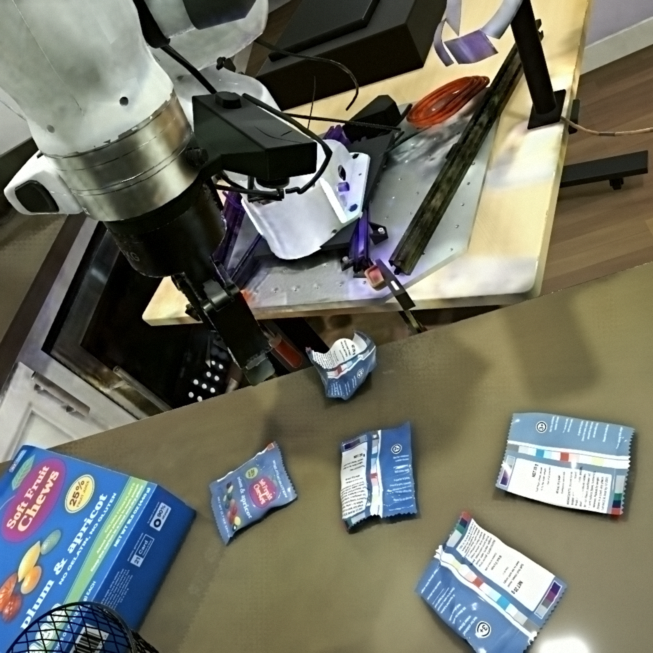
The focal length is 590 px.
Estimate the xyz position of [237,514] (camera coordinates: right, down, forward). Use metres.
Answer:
(-0.079, 0.167, 0.527)

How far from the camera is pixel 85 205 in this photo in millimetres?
359

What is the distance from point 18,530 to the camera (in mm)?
586

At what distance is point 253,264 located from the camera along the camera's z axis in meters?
0.942

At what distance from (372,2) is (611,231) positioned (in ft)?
3.260

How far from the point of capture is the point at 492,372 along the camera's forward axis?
50.2 cm

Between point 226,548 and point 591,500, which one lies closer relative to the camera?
point 591,500

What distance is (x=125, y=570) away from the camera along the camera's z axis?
503 mm

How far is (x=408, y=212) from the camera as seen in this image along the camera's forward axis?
85.8 cm

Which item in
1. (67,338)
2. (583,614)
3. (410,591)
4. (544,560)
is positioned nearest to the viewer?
(583,614)

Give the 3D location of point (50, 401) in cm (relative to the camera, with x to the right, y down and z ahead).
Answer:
(-51.2, 13.9, 109.8)

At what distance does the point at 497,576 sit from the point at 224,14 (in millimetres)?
406

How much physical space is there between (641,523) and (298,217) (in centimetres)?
58.4

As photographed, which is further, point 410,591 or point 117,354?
point 117,354

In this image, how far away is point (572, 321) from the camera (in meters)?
0.495

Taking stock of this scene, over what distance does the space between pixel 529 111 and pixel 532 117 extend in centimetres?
2.4

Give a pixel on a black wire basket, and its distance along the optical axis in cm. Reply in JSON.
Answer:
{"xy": [117, 616], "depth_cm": 39.2}

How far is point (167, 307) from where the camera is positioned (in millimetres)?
1037

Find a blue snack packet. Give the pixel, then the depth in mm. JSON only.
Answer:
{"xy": [233, 503], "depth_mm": 536}
